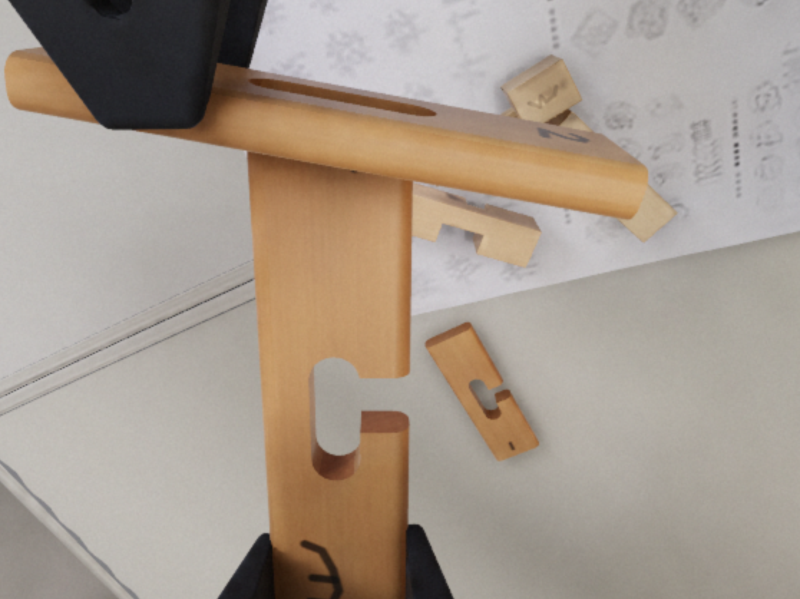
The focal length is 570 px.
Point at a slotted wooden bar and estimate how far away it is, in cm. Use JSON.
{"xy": [511, 165], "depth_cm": 8.1}
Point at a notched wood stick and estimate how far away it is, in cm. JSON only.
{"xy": [346, 235], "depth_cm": 9.6}
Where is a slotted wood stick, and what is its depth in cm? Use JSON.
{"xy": [499, 426], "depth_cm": 32.9}
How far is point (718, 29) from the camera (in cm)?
23.7
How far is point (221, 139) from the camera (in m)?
0.082
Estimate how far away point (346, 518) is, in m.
0.110
